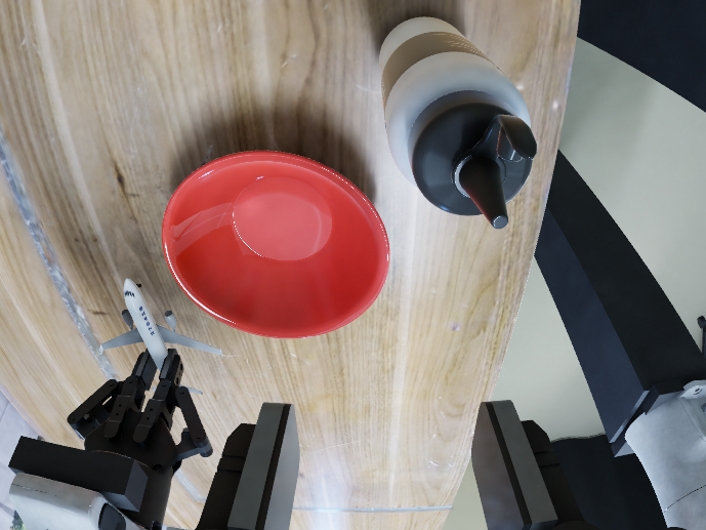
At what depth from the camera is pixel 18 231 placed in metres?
0.38

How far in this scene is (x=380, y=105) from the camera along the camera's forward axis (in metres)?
0.31

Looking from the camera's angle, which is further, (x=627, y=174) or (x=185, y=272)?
(x=627, y=174)

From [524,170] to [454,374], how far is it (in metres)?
0.37

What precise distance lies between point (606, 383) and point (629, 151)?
0.90 m

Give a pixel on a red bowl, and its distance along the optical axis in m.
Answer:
(259, 265), 0.382 m

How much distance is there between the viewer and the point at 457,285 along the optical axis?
0.41 metres

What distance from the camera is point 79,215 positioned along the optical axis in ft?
1.21

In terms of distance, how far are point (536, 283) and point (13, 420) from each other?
1.56 m

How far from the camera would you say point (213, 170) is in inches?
11.02

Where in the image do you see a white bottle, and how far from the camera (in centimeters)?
(413, 75), 17.2 centimeters

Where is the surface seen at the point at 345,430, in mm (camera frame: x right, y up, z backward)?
(-10, -211, -566)

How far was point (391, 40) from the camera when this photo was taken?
0.813ft

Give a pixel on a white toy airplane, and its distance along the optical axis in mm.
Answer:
[131,292], 336 mm

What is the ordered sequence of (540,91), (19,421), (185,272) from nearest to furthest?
(540,91)
(185,272)
(19,421)

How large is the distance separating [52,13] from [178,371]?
0.31 meters

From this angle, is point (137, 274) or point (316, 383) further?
point (316, 383)

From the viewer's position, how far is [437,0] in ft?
0.85

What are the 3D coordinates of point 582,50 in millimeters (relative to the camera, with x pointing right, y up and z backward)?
(617, 570, -1040)

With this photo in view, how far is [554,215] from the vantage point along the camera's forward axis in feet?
2.87
